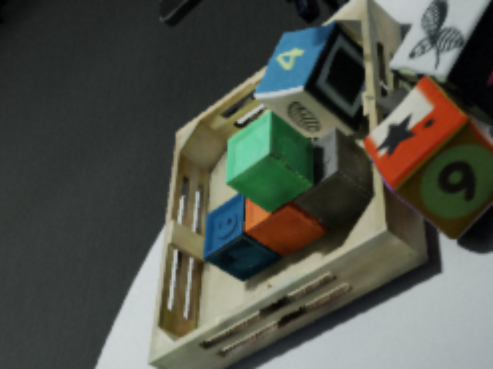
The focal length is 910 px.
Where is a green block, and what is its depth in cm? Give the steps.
Location: (288, 160)
Opposite edges: (234, 135), (305, 190)
Apparent size = √((305 - 234)² + (190 - 135)²) = 90 px
Actual size ≈ 8.3 cm
Distance = focal length · actual size / apparent size = 910 · 8.3 / 90 = 83.9 cm
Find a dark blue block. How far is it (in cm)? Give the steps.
Location: (222, 226)
Opposite edges: (214, 209), (253, 275)
Apparent size = √((253 - 214)² + (275 - 209)²) = 77 px
Actual size ≈ 7.4 cm
Distance = focal length · actual size / apparent size = 910 · 7.4 / 77 = 87.5 cm
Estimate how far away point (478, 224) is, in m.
0.705
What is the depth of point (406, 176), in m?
0.661
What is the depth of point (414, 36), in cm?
74.6
